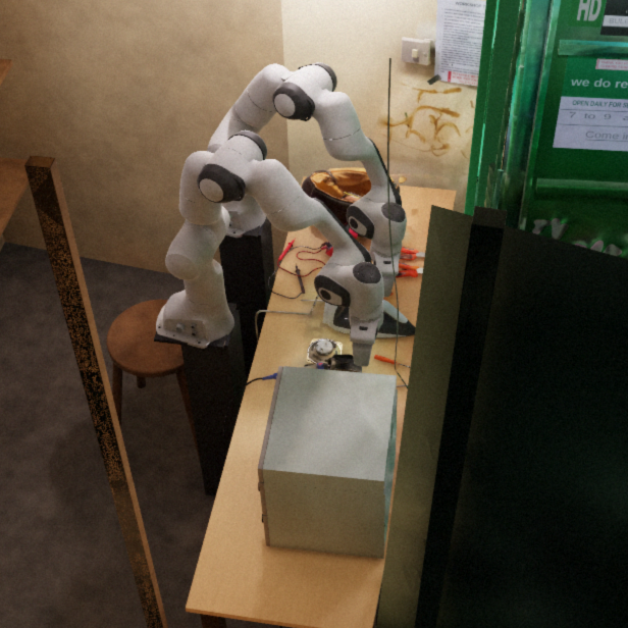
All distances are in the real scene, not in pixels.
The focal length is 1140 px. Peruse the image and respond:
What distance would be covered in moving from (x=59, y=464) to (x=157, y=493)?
0.370m

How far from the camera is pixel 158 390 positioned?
4138 millimetres

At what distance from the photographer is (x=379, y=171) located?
3213 millimetres

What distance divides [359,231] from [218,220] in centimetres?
44.4

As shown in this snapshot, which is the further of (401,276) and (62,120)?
(62,120)

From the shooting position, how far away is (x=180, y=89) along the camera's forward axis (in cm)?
380.0

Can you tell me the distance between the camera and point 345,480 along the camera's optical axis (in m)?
2.545

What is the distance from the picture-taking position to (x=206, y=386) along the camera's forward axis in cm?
339.7

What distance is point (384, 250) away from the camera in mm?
3203

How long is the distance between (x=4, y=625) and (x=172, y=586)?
1.702ft

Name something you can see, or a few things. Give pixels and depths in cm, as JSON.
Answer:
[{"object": "grey case", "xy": [349, 482], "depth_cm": 254.8}]

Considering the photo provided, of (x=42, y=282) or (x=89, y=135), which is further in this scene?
(x=42, y=282)

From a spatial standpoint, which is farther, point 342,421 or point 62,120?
point 62,120

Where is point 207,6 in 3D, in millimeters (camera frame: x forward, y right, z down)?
(3515, -332, -958)

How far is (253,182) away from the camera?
2.726 m

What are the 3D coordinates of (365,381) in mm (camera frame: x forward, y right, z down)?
(2717, 122, 160)

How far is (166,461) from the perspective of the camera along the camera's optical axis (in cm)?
392.8

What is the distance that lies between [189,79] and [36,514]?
5.004 feet
